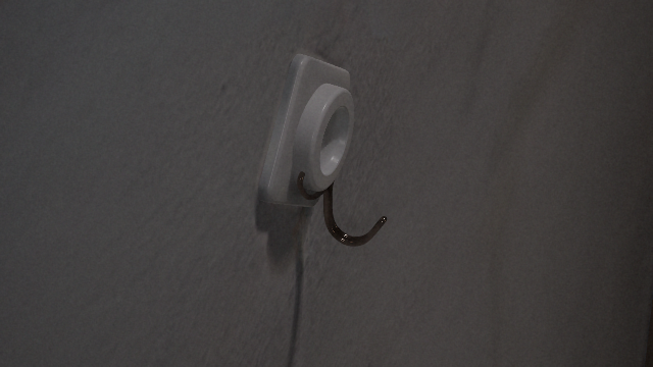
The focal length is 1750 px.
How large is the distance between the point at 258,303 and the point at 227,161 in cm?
5.9

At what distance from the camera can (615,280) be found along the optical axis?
1008 millimetres

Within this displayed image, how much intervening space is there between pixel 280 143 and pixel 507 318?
33.9 cm

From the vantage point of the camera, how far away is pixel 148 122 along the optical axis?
37.5 cm

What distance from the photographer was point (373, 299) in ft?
1.856

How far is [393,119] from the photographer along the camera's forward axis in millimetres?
535

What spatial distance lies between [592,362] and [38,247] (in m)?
0.701

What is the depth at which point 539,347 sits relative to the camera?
846 millimetres

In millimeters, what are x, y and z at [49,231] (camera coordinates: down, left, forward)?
(10, 55, 346)

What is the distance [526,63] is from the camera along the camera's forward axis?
2.215ft

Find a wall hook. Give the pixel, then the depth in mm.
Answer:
(311, 98), 451 mm

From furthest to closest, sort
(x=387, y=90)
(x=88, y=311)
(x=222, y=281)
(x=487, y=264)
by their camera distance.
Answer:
(x=487, y=264)
(x=387, y=90)
(x=222, y=281)
(x=88, y=311)

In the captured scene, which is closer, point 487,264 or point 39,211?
point 39,211

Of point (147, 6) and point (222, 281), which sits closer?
point (147, 6)

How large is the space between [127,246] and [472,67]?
0.814ft

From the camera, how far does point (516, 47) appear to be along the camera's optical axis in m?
0.654

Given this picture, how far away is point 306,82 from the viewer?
1.463 feet

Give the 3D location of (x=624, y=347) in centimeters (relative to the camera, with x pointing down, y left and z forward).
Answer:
(10.4, -19.0, 111.0)
